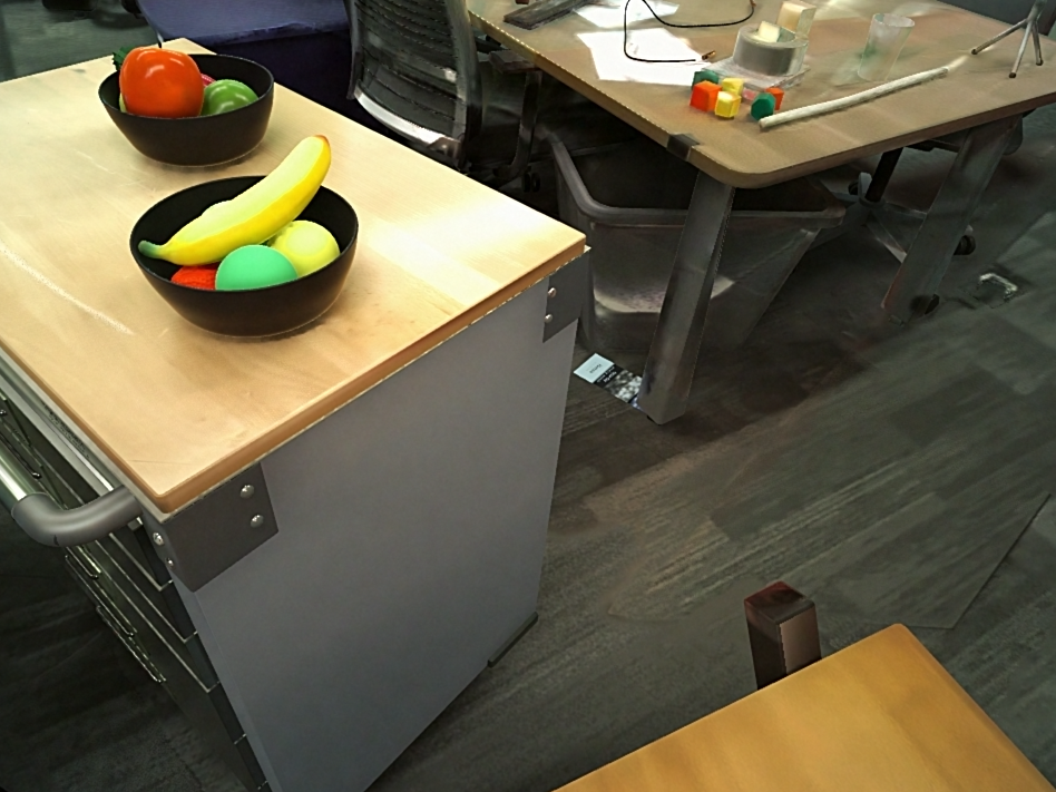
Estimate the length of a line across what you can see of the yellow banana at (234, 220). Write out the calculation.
True size ~ 15.4 cm
Opposite edges: (170, 261), (330, 161)
Size in pixels = sqrt((330 - 170)**2 + (261 - 161)**2) = 189 px
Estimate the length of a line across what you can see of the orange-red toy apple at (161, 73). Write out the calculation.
True size ~ 6.1 cm
Opposite edges: (161, 49), (161, 117)
Size in pixels = 117 - 49 = 68 px
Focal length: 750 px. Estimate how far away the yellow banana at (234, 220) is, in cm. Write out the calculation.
Distance = focal length * true size / size in pixels = 750 * 15.4 / 189 = 61.1 cm
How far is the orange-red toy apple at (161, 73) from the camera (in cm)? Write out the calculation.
Distance = focal length * true size / size in pixels = 750 * 6.1 / 68 = 67.3 cm
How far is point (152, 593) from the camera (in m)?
0.623
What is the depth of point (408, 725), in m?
1.035
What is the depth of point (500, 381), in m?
0.744
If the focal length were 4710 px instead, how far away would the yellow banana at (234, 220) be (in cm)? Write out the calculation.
Distance = focal length * true size / size in pixels = 4710 * 15.4 / 189 = 383.8 cm
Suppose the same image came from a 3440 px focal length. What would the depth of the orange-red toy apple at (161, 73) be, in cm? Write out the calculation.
Distance = focal length * true size / size in pixels = 3440 * 6.1 / 68 = 308.6 cm
